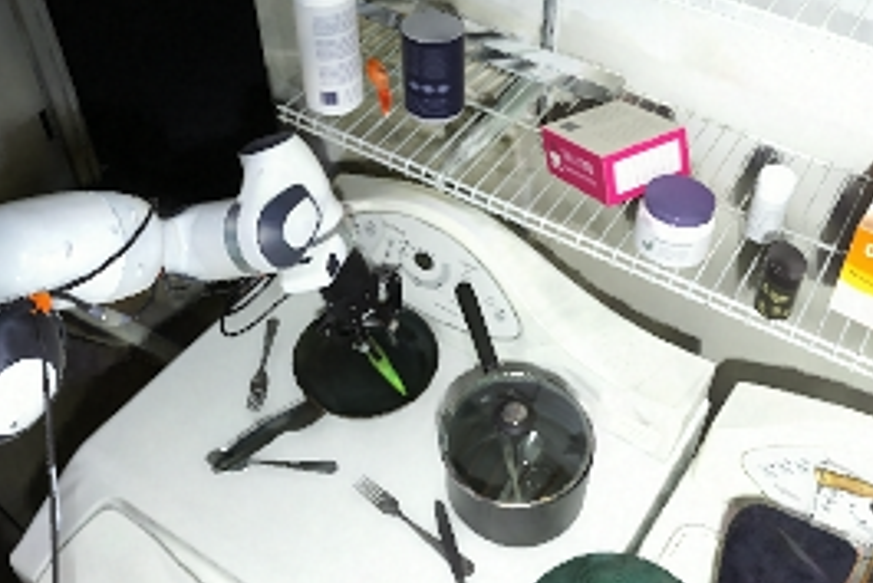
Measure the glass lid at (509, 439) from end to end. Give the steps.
Real span ≈ 18.9 cm
Edges: (438, 439), (592, 439)
Apparent span = 592 - 438 = 154 px
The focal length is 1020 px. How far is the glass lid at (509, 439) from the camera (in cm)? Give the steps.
Distance from the camera = focal length * real span / apparent span = 1020 * 18.9 / 154 = 125.2 cm
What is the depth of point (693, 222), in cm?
115.8
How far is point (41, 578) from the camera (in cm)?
129.4
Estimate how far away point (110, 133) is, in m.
2.84
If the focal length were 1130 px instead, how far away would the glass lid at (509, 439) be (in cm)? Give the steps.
Distance from the camera = focal length * real span / apparent span = 1130 * 18.9 / 154 = 138.7 cm
